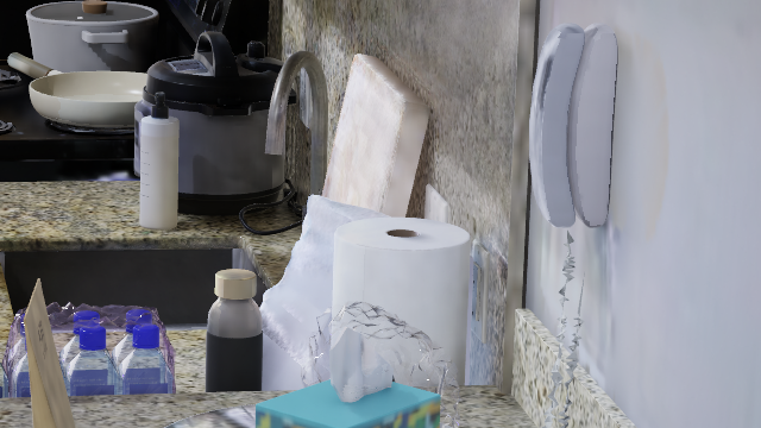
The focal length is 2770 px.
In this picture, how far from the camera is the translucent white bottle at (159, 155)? 4.41 m.
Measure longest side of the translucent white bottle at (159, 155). 0.18 m.
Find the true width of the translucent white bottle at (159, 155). 0.06 m.
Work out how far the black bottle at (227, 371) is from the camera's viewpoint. 3.30 m.
